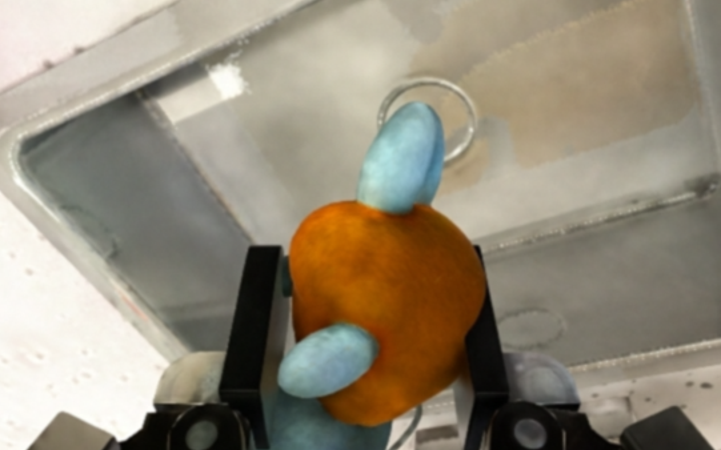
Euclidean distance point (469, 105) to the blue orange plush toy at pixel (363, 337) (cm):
16.0
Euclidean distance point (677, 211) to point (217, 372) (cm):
21.6
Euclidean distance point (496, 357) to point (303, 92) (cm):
16.7
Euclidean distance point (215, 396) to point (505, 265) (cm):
19.3
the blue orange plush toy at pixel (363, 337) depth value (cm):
9.7
